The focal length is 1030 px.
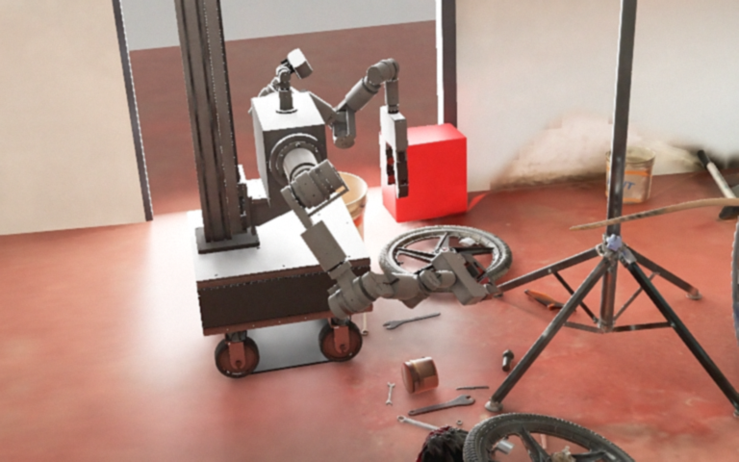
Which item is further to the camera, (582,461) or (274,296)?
(274,296)

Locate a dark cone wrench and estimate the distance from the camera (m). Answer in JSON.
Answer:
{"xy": [445, 405], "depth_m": 3.040}

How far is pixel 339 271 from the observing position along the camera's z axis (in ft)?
9.052

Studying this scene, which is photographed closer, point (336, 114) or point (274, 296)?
point (274, 296)

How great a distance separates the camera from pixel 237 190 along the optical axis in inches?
121.77

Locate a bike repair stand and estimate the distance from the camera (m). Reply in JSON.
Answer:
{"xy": [609, 247], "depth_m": 3.059}

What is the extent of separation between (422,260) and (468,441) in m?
1.307

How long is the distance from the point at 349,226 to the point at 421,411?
0.632m

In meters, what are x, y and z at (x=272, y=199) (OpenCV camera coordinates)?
(-0.284, -0.092, 3.034)

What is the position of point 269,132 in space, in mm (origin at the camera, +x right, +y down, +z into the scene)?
(-284, -281, 2947)

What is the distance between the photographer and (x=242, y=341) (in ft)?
10.373

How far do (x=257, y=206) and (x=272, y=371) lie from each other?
53.4 cm

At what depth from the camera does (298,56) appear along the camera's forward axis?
3.036m

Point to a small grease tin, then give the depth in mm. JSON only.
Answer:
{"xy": [412, 372], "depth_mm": 3057}

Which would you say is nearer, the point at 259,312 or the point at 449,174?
the point at 259,312

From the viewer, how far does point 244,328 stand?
3.079 metres

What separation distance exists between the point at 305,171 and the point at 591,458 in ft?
3.500

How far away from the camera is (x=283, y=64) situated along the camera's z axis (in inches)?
120.91

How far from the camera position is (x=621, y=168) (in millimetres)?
3003

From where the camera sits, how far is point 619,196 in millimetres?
3040
